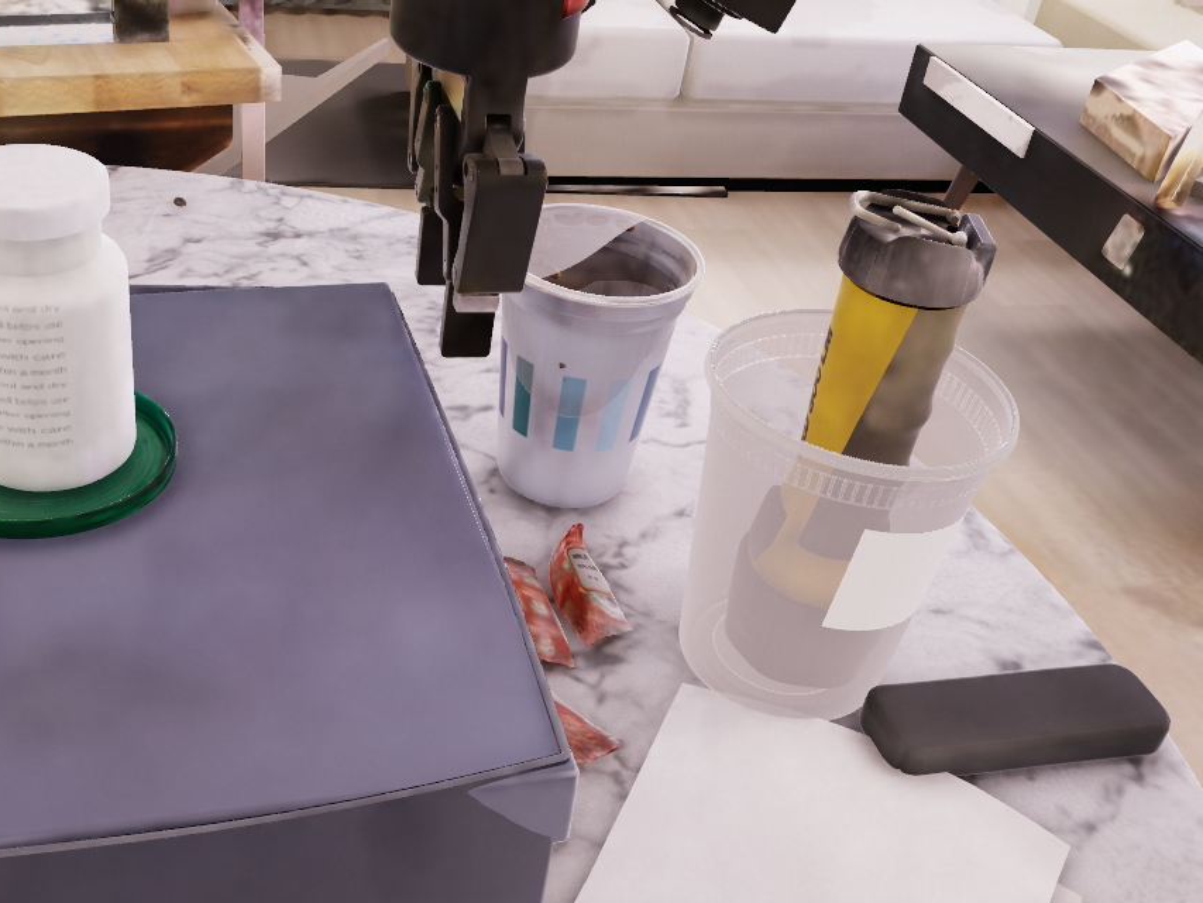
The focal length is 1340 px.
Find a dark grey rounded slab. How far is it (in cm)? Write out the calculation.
Location: (939, 716)
Opposite edges: (867, 735), (1163, 706)
Size in pixels = √((1163 − 867)² + (735 − 706)²) = 297 px
Physical size ≈ 12.7 cm
Depth = focal length × physical size ÷ size in pixels = 1340 × 12.7 ÷ 297 = 57.3 cm
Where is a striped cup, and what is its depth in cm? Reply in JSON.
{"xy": [528, 450], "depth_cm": 63.8}
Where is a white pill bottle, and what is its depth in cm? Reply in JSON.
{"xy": [47, 400], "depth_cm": 40.5}
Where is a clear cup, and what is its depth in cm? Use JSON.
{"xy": [782, 635], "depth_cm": 52.0}
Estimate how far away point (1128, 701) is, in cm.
55.1
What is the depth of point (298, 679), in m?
0.374
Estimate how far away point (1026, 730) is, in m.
0.532
